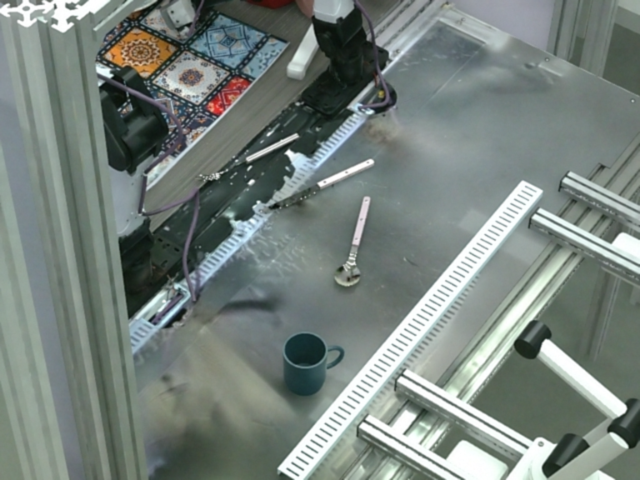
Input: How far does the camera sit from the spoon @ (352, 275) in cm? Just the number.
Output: 258
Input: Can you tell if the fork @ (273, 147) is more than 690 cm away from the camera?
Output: no
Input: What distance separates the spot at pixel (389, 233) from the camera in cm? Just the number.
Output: 265
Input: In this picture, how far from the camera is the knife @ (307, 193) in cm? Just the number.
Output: 270
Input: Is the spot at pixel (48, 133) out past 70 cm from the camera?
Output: yes
